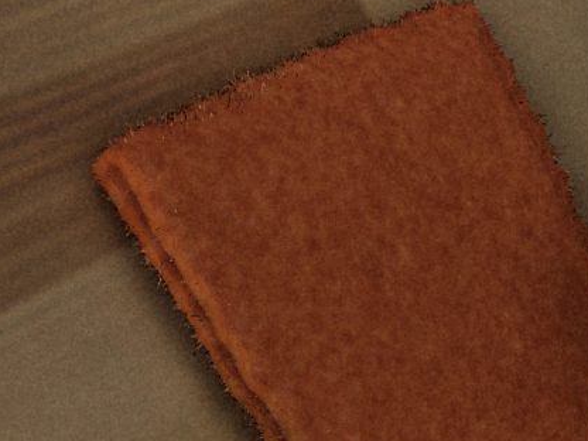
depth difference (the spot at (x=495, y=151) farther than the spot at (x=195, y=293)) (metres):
0.048
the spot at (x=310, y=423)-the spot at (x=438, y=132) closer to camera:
spot at (x=310, y=423)
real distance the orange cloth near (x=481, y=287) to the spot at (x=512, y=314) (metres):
0.009
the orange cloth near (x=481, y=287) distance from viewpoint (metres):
0.217
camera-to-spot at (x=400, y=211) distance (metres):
0.210
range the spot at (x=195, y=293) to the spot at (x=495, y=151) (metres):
0.080
